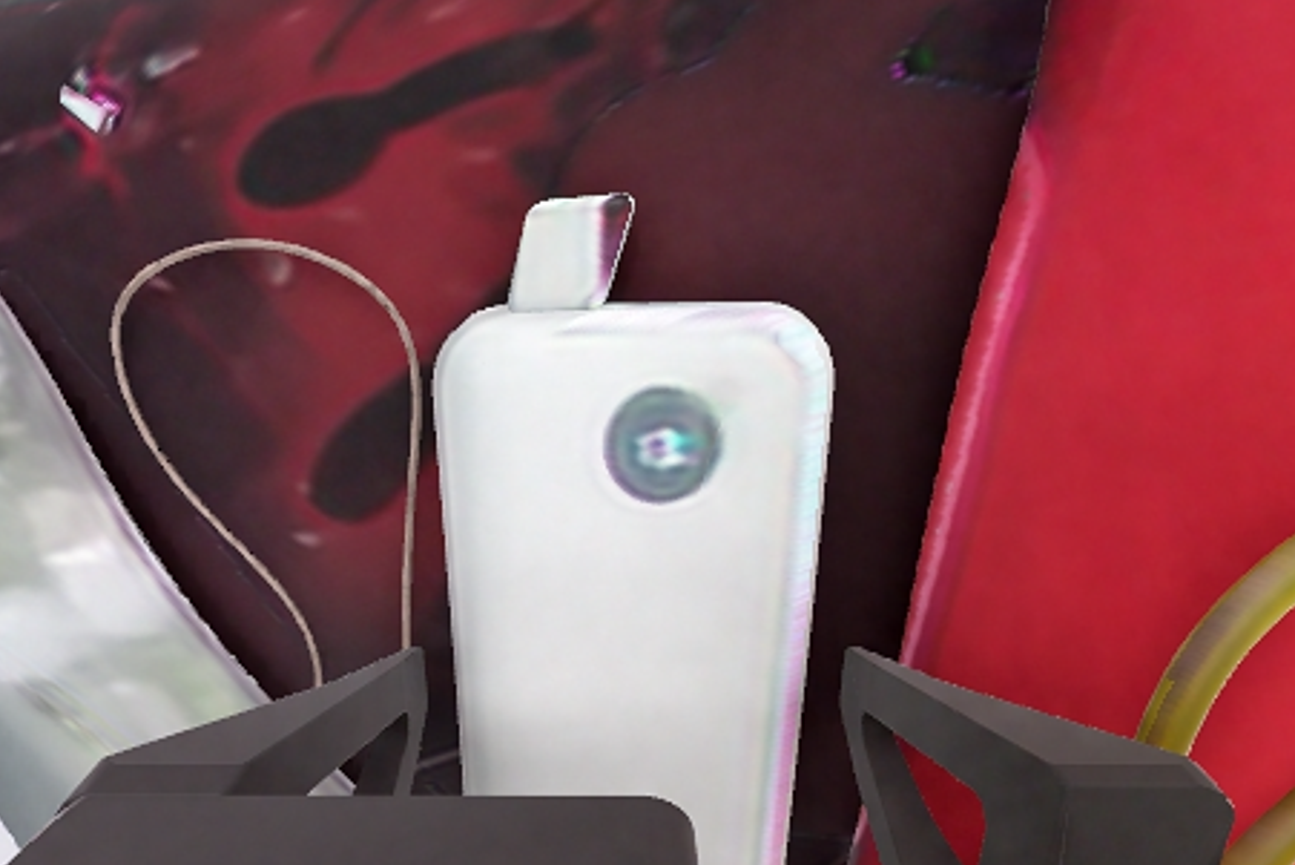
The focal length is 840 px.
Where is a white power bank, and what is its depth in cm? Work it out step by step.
Position in the image: (615, 504)
Edges: (445, 552), (815, 587)
Size in the image = sqrt((815 - 445)^2 + (587 - 552)^2) = 372 px
True size: about 7.0 cm
Depth = focal length * true size / size in the image = 840 * 7.0 / 372 = 15.8 cm
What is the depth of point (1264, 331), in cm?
12.3
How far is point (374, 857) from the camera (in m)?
0.086
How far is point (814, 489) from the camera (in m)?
0.150
